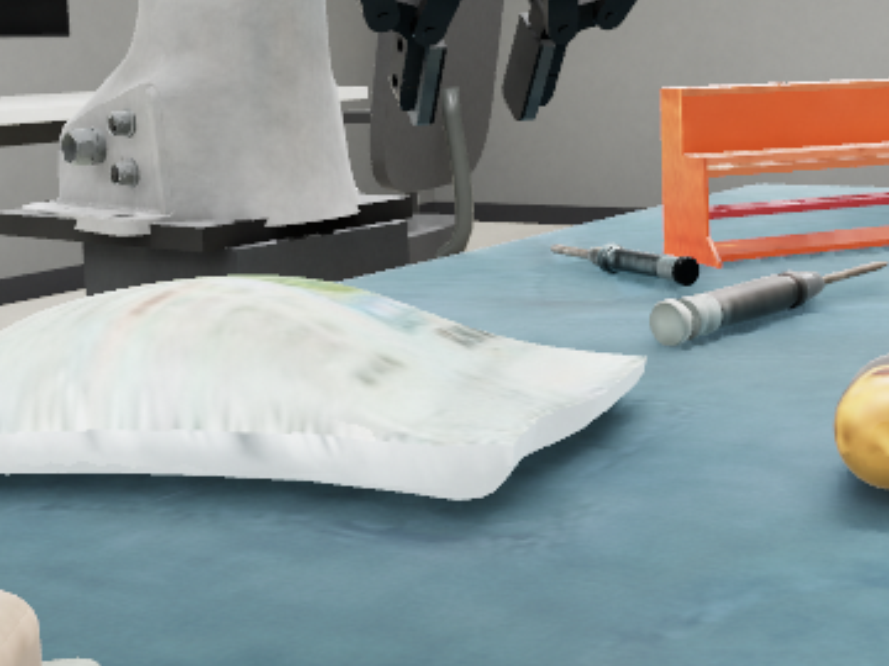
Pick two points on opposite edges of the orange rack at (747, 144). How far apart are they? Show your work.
Real size ≈ 8.7 cm
Edge pixels: (835, 81), (841, 249)
Size in pixels = √((841 − 835)² + (249 − 81)²) = 168 px
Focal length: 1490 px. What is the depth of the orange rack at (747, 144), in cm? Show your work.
Distance from the camera = focal length × real size ÷ size in pixels = 1490 × 8.7 ÷ 168 = 77.2 cm
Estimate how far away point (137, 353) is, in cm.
37.7
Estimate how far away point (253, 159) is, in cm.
87.2
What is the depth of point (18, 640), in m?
0.23
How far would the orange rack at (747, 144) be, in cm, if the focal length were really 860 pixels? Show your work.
Distance from the camera = focal length × real size ÷ size in pixels = 860 × 8.7 ÷ 168 = 44.5 cm
